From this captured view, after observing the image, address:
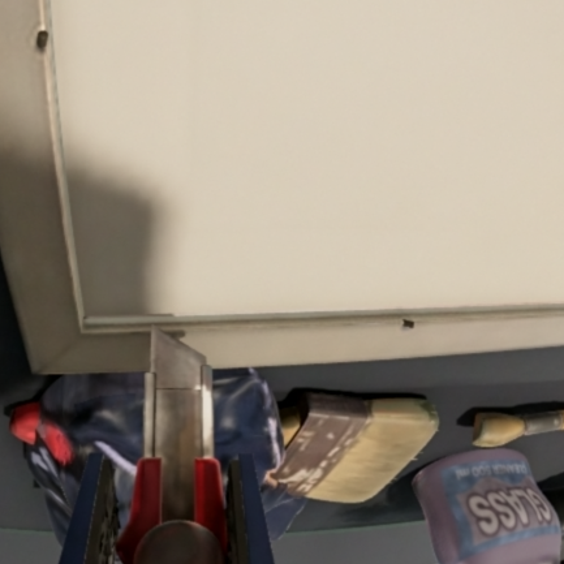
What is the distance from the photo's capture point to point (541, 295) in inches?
8.08

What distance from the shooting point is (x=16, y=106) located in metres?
0.110

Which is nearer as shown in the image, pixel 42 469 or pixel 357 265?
pixel 357 265

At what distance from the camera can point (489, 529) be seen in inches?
10.51

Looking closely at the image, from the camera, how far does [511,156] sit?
0.157 metres

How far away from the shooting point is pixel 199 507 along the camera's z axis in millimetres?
130

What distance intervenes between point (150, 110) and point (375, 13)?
0.199 ft

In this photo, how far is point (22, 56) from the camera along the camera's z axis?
10.3 cm

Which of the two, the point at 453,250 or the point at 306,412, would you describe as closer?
the point at 453,250

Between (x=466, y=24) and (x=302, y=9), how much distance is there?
4.5 cm

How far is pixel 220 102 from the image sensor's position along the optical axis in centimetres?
12.8

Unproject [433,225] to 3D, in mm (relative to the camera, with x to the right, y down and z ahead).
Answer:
(49, -18, 169)

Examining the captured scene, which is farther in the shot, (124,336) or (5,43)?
(124,336)

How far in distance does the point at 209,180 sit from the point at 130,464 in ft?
0.394

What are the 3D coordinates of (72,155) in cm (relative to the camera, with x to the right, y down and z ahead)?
(-5.3, -3.3, 12.8)

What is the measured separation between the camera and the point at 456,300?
196 mm

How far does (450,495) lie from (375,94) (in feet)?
0.796
